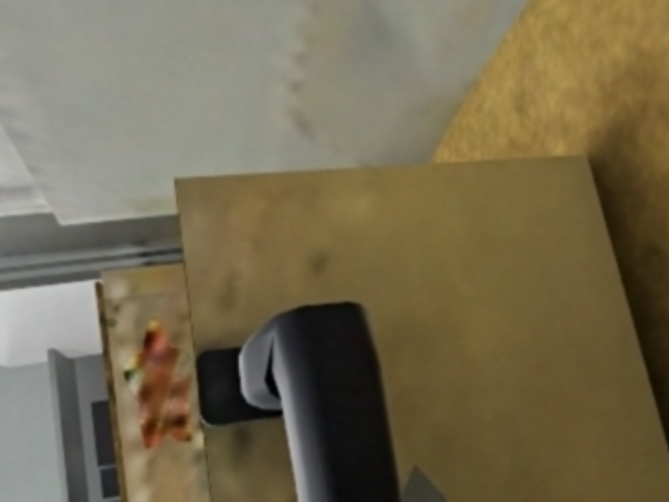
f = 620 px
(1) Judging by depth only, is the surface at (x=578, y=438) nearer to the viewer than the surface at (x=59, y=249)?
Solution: yes
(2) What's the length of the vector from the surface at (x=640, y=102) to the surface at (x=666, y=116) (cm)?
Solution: Close to 1.5 cm.
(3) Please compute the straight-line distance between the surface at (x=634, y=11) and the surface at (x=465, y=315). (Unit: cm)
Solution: Best guess: 13.1 cm.
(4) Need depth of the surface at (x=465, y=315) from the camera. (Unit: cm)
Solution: 22.3 cm, roughly.
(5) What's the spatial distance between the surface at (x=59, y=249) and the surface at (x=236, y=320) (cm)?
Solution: Approximately 27.4 cm.
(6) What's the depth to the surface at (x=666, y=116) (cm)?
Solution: Depth: 22.4 cm.
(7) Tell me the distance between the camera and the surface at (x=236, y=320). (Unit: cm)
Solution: Looks like 20.8 cm.
